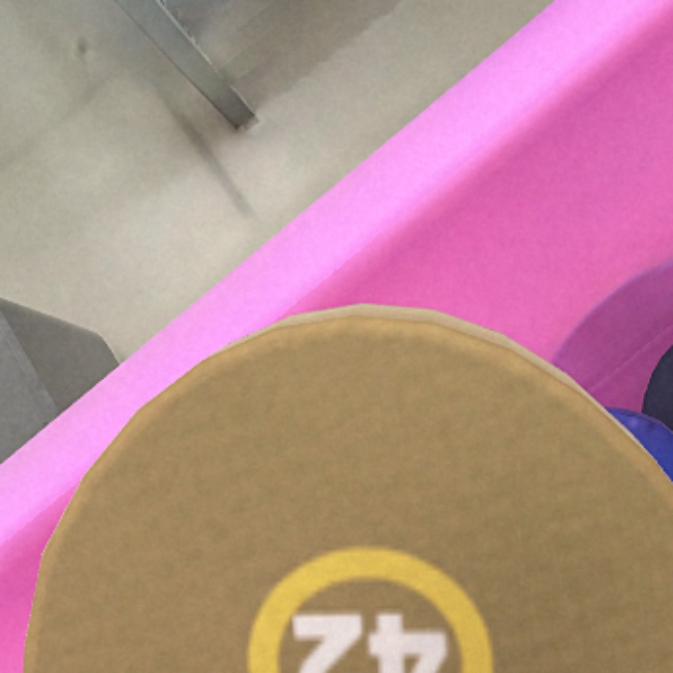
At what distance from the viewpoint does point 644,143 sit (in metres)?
0.237

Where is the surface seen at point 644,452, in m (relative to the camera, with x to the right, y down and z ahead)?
(0.030, 0.011, 0.086)

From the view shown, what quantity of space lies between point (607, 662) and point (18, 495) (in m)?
0.157

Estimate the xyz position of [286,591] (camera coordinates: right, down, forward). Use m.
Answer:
(-0.005, 0.026, 0.091)

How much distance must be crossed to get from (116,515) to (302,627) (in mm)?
22

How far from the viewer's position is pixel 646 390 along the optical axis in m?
0.425

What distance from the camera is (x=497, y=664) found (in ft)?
0.294

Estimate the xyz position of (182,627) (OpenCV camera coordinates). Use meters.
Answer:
(-0.016, 0.030, 0.093)

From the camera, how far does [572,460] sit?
0.086 metres

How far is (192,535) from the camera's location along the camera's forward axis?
0.300ft

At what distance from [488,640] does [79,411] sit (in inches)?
5.53

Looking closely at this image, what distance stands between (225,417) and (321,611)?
22 mm

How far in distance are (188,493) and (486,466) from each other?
0.030 meters

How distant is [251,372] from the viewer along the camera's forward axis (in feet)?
0.290

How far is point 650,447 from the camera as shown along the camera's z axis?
0.392m

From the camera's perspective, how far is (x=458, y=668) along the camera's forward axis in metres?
0.090

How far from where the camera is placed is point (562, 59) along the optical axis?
19.1 centimetres
